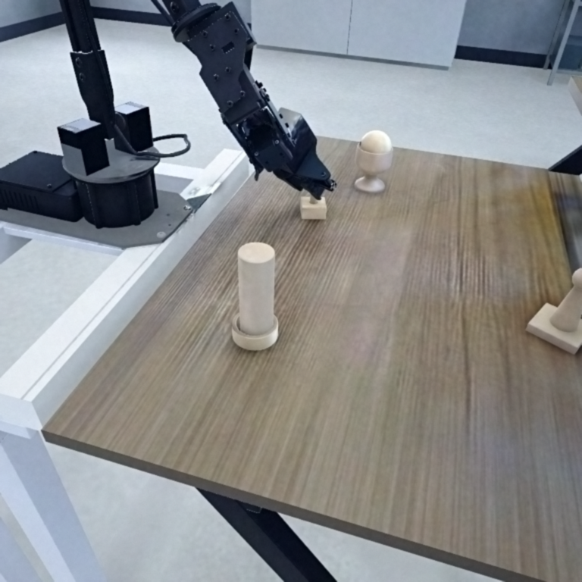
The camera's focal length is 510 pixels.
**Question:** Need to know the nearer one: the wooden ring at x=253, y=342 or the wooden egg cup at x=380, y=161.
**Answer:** That would be the wooden ring.

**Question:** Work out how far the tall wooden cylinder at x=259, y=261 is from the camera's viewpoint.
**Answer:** I'd say 39.2 cm.

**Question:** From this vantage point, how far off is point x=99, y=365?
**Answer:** It's roughly 42.4 cm from the lens.

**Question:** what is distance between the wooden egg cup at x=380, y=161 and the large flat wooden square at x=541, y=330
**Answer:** Approximately 29.9 cm.

